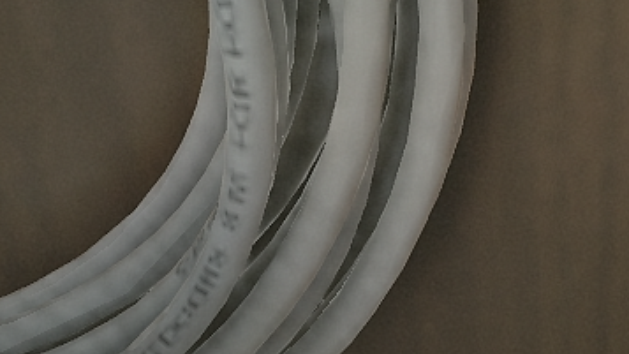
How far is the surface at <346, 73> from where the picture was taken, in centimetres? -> About 12.5 cm from the camera.
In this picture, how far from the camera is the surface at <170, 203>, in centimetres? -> It's 15.1 cm away.
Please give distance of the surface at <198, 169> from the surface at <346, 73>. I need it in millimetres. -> Roughly 30 mm.
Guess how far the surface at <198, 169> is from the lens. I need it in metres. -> The surface at <198, 169> sits about 0.149 m away.
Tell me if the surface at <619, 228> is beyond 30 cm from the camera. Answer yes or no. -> no
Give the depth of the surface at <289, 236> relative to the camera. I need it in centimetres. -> Its depth is about 13.6 cm.
